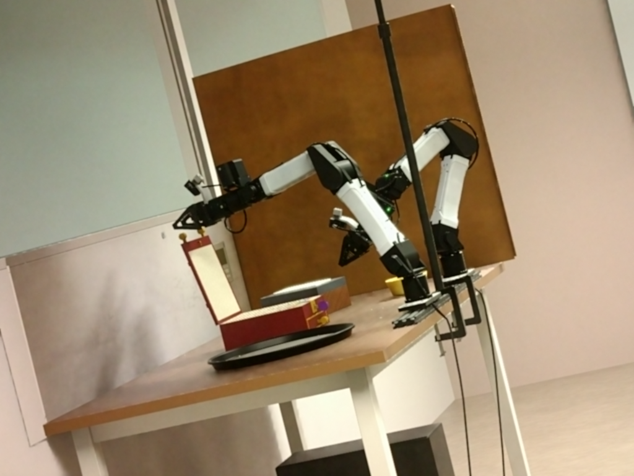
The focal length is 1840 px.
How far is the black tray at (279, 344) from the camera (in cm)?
431.0
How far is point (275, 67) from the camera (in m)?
5.572
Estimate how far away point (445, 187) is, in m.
4.924
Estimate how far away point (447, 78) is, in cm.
541.8
